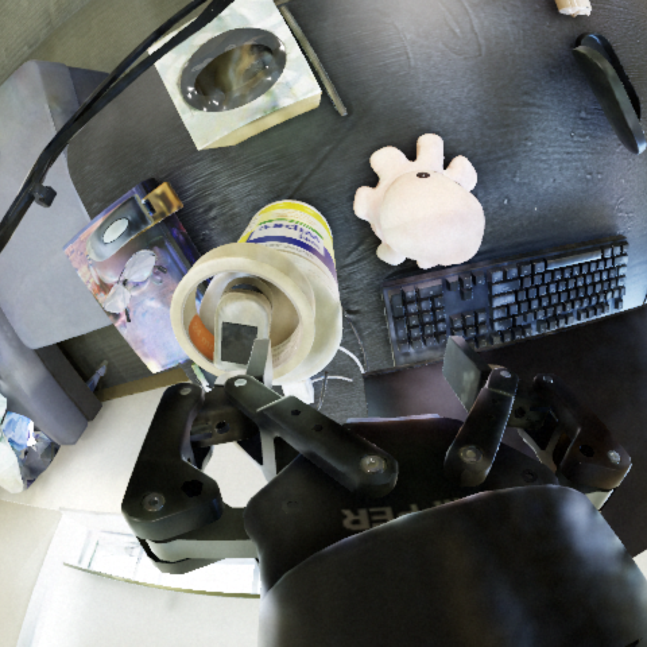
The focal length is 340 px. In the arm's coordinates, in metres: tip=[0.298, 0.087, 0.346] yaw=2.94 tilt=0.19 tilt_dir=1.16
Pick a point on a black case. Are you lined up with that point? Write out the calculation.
Black case: pixel (618, 104)
Going straight down, the gripper lands at: (333, 213)
Gap right in the picture ~ 0.340 m
Gap up in the picture ~ 0.205 m
Picture right, in the arm's axes = (cos(yaw), sin(yaw)) = (cos(2.94), sin(2.94)) = (-0.980, 0.200)
Picture up, in the arm's axes = (-sin(yaw), cos(yaw)) = (-0.200, -0.980)
Move = gap right * picture right + gap up * picture up = 0.340 * (-0.980, 0.200) + 0.205 * (-0.200, -0.980) = (-0.374, -0.133) m
Goal = tip + move = (0.298, 0.087) + (-0.374, -0.133) = (-0.076, -0.046) m
Distance to move = sqrt((-0.374)**2 + (-0.133)**2) = 0.397 m
Lined up (within 0.02 m)? 0.397 >= 0.02, so no
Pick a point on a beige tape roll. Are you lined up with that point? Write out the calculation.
Beige tape roll: pixel (239, 260)
Going straight down, the gripper lands at: (333, 213)
Gap right in the picture ~ -0.065 m
Gap up in the picture ~ 0.031 m, after correcting for the viewing angle (in raw pixels, the point is below the landing spot)
Picture right, in the arm's axes = (cos(yaw), sin(yaw)) = (cos(2.94), sin(2.94)) = (-0.980, 0.200)
Picture up, in the arm's axes = (-sin(yaw), cos(yaw)) = (-0.200, -0.980)
Move = gap right * picture right + gap up * picture up = -0.065 * (-0.980, 0.200) + 0.031 * (-0.200, -0.980) = (0.058, -0.043) m
Goal = tip + move = (0.298, 0.087) + (0.058, -0.043) = (0.356, 0.044) m
Distance to move = sqrt(0.058**2 + (-0.043)**2) = 0.072 m
Lined up (within 0.02 m)? 0.072 >= 0.02, so no
